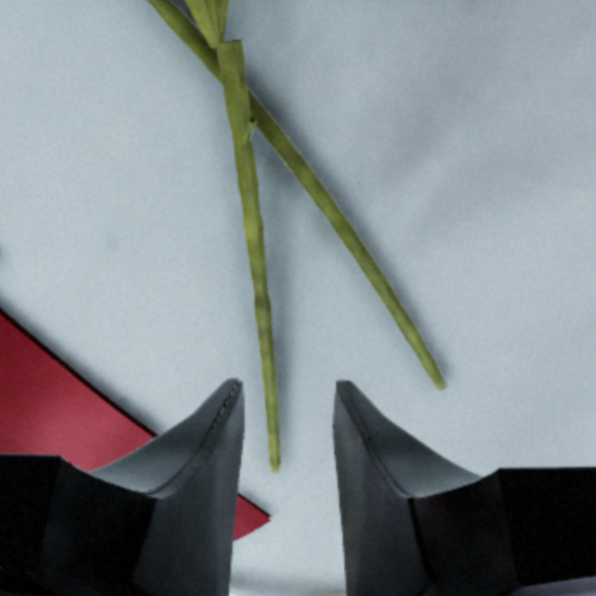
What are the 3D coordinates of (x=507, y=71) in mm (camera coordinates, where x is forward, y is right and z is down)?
(135, 62, -72)

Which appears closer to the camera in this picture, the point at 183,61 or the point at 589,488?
the point at 589,488

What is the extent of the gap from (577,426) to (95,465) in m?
0.241

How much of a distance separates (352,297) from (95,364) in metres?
0.109

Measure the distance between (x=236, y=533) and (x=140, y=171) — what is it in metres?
0.196

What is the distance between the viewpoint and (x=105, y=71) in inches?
5.38

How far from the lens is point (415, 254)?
0.556ft

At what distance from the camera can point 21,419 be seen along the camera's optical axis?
0.681ft

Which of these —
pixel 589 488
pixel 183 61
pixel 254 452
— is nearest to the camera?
pixel 589 488

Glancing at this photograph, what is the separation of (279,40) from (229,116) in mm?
30

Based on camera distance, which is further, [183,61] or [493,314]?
[493,314]

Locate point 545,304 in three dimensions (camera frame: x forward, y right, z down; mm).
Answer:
(178, 95, -1)

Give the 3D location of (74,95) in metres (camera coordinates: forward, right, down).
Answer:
(0.140, -0.068, -0.067)

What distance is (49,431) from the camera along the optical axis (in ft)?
0.694

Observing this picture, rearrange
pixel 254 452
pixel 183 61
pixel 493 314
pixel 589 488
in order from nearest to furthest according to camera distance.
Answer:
pixel 589 488, pixel 183 61, pixel 493 314, pixel 254 452

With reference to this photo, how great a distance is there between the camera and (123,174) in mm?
155

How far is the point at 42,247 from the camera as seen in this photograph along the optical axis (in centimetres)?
16.8

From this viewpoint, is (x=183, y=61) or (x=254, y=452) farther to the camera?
(x=254, y=452)

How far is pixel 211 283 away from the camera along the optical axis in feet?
0.581

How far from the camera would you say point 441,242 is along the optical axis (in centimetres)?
16.7

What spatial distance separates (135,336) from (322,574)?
0.209 meters

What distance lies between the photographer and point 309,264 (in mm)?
173

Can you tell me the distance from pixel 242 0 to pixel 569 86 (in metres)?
0.100
